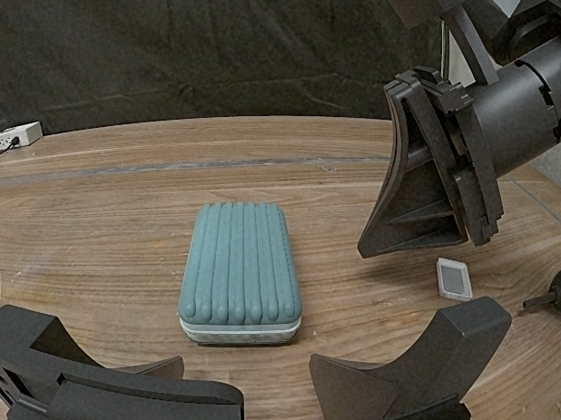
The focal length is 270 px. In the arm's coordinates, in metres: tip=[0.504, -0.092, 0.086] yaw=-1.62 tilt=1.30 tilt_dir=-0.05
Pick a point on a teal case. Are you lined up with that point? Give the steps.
Teal case: at (245, 284)
Spot straight below the gripper: (247, 375)
Gap right in the picture: about 0.000 m
Gap up in the picture: about 0.041 m
Picture right, in the arm's axes = (cos(yaw), sin(yaw)) = (cos(-1.62), sin(-1.62)) = (-0.049, -0.999)
Picture up, in the arm's axes = (-sin(yaw), cos(yaw)) = (0.999, -0.049)
Move = gap right * picture right + gap up * picture up = 0.000 * (-0.049, -0.999) + 0.041 * (0.999, -0.049) = (0.041, -0.002) m
Target = tip + move = (0.504, -0.092) + (0.041, -0.002) = (0.545, -0.094) m
Distance to move = sqrt(0.041^2 + (-0.002)^2) = 0.041 m
Lined up (within 0.02 m)? 0.041 >= 0.02, so no
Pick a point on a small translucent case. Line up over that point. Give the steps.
Small translucent case: at (457, 273)
Spot straight below the gripper: (247, 375)
Gap right in the picture: about 0.198 m
Gap up in the picture: about 0.060 m
Picture right, in the arm's axes = (cos(yaw), sin(yaw)) = (cos(-1.62), sin(-1.62)) = (-0.049, -0.999)
Picture up, in the arm's axes = (-sin(yaw), cos(yaw)) = (0.999, -0.049)
Move = gap right * picture right + gap up * picture up = 0.198 * (-0.049, -0.999) + 0.060 * (0.999, -0.049) = (0.050, -0.201) m
Target = tip + move = (0.504, -0.092) + (0.050, -0.201) = (0.554, -0.293) m
Distance to move = sqrt(0.050^2 + (-0.201)^2) = 0.207 m
Already lined up (within 0.02 m)? 0.207 >= 0.02, so no
